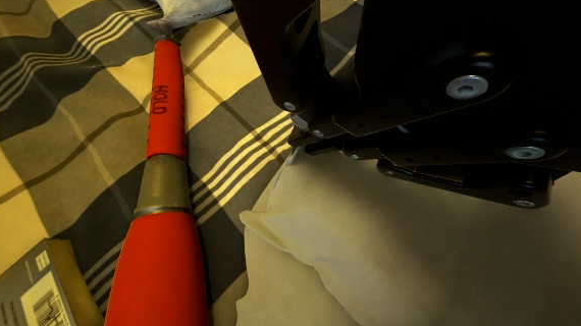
1. What depth would a depth sensor at the camera report for the red bat at (141, 315)?
About 13.0 cm
2. Which has the lower depth value, the surface at (511, 117) or the surface at (300, 225)?
The surface at (511, 117)
3. Find out if the surface at (231, 9) is farther than 50 cm from the camera
Write 1 for yes and 0 for no.
0
4. distance camera the surface at (133, 316)
About 12.9 cm
5. From the camera, how far is the surface at (351, 68)?
About 7.2 cm
6. Of the surface at (197, 289) and the surface at (332, 72), which is a longer way from the camera?
The surface at (332, 72)
